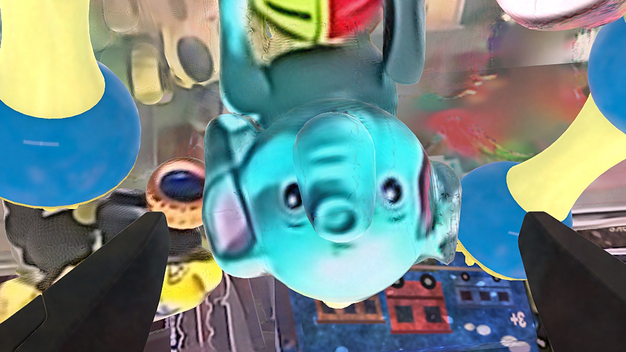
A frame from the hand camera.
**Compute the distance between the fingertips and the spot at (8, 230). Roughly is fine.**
20 cm

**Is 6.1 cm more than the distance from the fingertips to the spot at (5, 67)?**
nope

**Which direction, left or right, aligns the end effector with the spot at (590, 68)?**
right

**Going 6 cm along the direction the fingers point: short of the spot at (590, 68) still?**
yep

